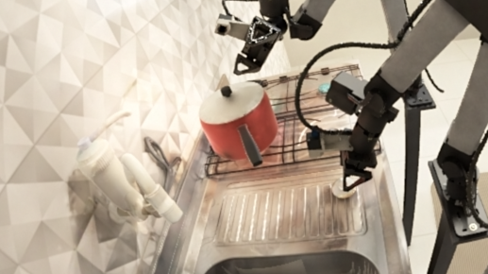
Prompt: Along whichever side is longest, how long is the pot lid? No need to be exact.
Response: approximately 7 inches

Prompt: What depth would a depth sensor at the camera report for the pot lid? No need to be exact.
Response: approximately 31 inches

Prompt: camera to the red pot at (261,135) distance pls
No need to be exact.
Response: approximately 32 inches

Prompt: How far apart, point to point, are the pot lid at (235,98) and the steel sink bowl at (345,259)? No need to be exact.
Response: approximately 18 inches

